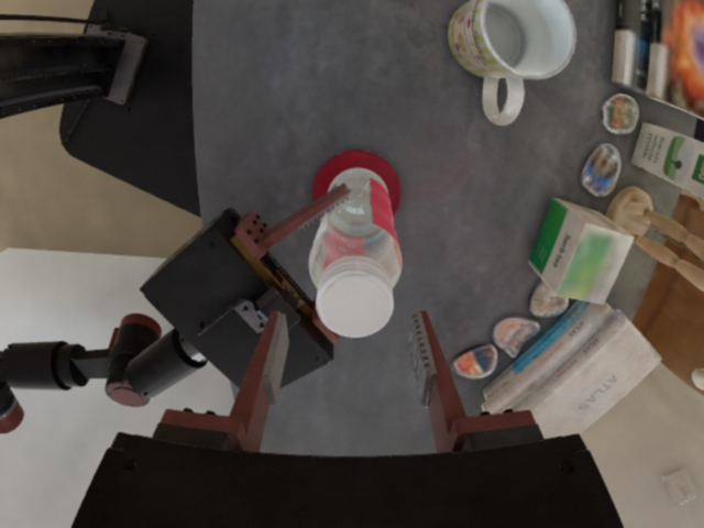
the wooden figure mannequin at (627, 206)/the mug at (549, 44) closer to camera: the mug
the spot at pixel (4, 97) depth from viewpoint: 372 millimetres
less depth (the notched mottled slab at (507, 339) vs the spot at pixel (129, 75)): the notched mottled slab at (507, 339)
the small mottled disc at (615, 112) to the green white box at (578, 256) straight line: 169 millimetres
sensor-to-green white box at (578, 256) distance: 309 millimetres
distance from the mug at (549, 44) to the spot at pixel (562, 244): 193 millimetres
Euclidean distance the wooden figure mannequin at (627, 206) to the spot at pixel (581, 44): 186 millimetres
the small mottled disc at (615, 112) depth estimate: 299 millimetres
